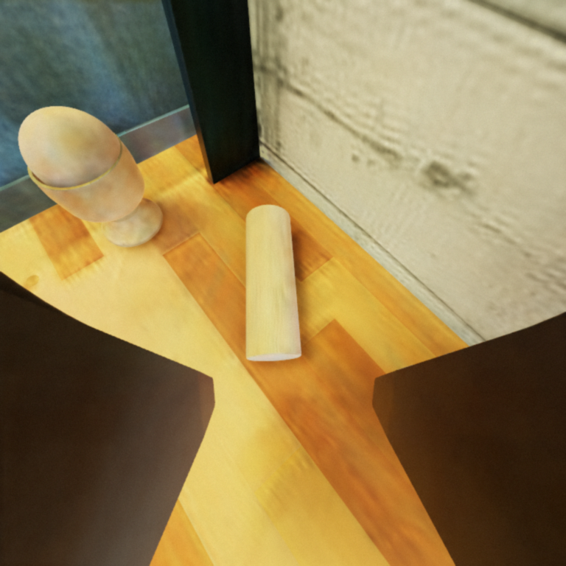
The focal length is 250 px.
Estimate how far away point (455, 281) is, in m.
0.130
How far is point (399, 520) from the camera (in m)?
0.119
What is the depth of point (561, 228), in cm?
8.3
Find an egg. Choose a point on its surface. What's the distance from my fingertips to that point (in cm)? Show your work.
Where the fingertips would meet: pixel (293, 390), depth ≈ 9.0 cm
Egg: pixel (88, 153), depth ≈ 11.8 cm
Ahead = object depth - fingertip depth = 11.8 - 9.0 = 2.8 cm
Right of the fingertips ≈ -9.5 cm
Down from the fingertips ≈ -9.8 cm
Straight-line distance = √(ahead² + right² + down²) = √(2.8² + (-9.5)² + (-9.8)²) = 13.9 cm
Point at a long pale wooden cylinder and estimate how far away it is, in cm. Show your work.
Pixel: (264, 240)
Edge pixels: (273, 204), (273, 360)
Apparent size = 360 - 204 = 156 px
Real size ≈ 9.0 cm
Distance = focal length × real size / apparent size = 250 × 9.0 / 156 = 14.4 cm
